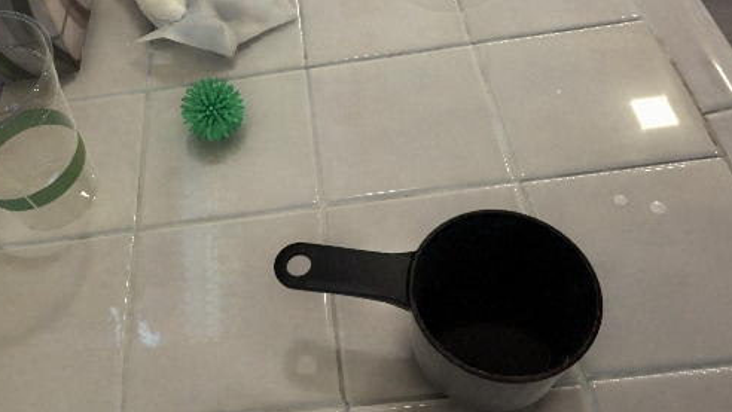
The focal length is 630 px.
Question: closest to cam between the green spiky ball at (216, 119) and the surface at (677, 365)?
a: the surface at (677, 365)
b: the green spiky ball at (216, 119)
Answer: a

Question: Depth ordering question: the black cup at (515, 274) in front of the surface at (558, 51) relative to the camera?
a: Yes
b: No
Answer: a

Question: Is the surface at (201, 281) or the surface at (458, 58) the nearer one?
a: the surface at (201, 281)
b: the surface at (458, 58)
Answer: a

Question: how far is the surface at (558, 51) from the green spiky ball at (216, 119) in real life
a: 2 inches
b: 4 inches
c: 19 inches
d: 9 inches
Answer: d

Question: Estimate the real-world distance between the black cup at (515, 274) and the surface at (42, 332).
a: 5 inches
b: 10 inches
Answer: b

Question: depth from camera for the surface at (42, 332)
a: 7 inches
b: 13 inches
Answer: b

